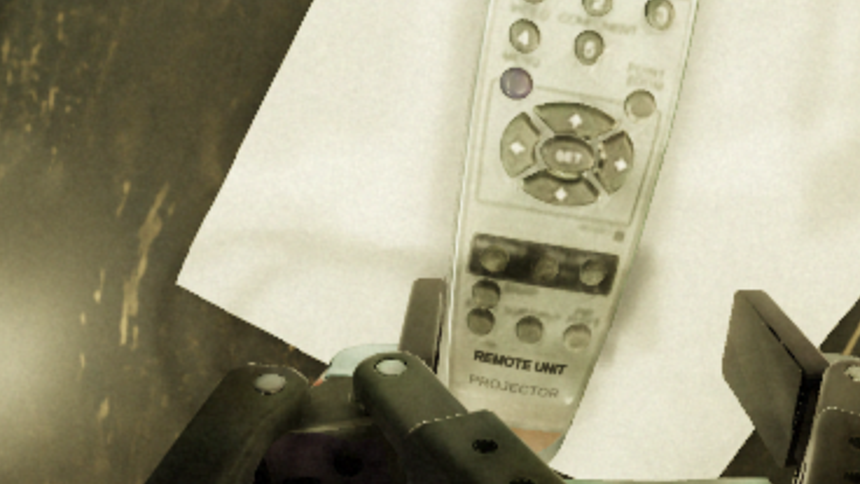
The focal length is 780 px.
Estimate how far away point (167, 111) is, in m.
0.19
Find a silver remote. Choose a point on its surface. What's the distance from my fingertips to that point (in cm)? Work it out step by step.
Where the fingertips would meet: pixel (587, 312), depth ≈ 17.2 cm
Silver remote: pixel (536, 90), depth ≈ 16.5 cm
Forward = object depth − fingertip depth = 16.5 − 17.2 = -0.7 cm
Right of the fingertips ≈ -1.2 cm
Down from the fingertips ≈ -4.8 cm
Straight-line distance = √(forward² + right² + down²) = √((-0.7)² + (-1.2)² + (-4.8)²) = 5.0 cm
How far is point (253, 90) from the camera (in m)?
0.18
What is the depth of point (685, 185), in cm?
19.0
